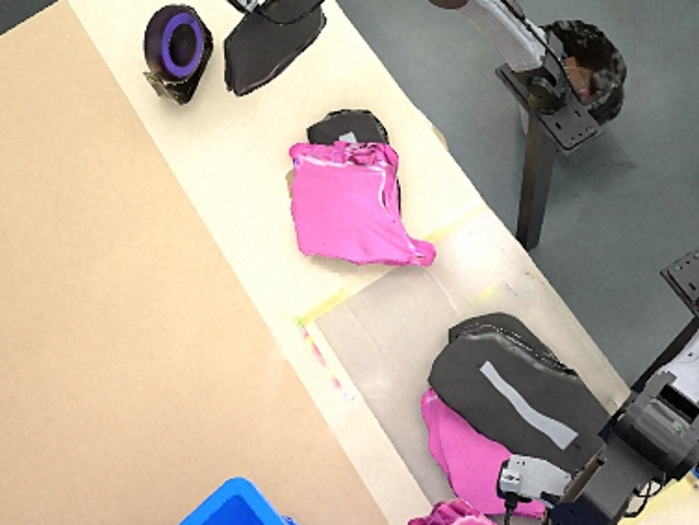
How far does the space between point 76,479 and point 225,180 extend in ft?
1.863

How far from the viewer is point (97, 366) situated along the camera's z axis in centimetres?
149.2

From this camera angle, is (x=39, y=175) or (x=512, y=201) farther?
(x=512, y=201)

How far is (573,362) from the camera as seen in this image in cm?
138.1

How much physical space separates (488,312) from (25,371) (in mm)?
800

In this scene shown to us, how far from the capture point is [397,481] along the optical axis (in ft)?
4.465

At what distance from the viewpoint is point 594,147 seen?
2286 millimetres

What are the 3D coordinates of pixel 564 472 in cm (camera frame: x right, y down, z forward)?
(24.2, 23.6, 97.3)

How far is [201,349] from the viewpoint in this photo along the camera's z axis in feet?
4.841

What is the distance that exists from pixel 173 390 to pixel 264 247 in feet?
0.943

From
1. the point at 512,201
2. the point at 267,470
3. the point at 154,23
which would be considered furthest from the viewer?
the point at 512,201

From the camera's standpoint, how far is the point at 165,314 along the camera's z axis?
150.5 centimetres

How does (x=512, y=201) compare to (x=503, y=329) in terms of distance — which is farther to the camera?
(x=512, y=201)

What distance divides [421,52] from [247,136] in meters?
1.006

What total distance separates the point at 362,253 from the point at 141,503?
0.540 meters

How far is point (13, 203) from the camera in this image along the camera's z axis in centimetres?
161.8

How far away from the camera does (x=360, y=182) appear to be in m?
1.487

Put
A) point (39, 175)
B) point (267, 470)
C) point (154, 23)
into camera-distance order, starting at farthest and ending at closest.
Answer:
point (39, 175) → point (154, 23) → point (267, 470)

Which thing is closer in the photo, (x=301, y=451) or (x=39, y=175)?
(x=301, y=451)

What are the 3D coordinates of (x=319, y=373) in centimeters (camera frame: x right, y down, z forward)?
(-4.9, 18.4, 143.3)

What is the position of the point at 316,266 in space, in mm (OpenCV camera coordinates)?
(-57, 7, 1494)

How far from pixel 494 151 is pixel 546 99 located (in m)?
0.884

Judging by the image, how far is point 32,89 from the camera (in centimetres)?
169.2
